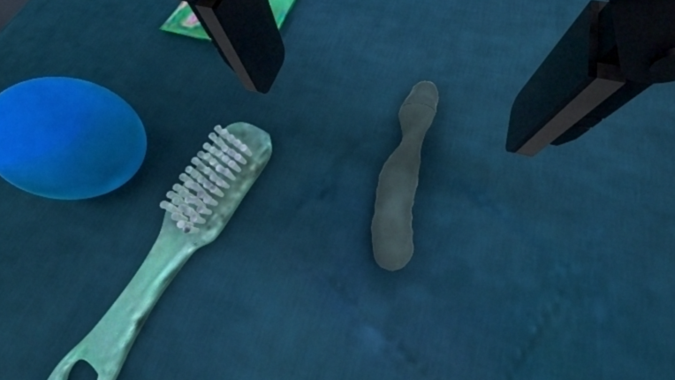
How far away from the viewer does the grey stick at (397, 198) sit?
0.141 m
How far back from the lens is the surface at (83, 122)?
0.133 m
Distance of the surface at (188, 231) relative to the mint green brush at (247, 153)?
0.051 m
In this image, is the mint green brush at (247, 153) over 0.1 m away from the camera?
yes
